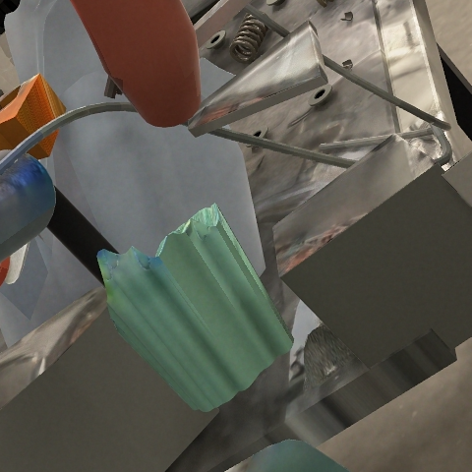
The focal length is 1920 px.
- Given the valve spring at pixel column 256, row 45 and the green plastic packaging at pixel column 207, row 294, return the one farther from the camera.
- the valve spring
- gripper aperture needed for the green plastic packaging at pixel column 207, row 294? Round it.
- 9 cm
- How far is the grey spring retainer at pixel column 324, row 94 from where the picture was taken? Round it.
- 163 cm
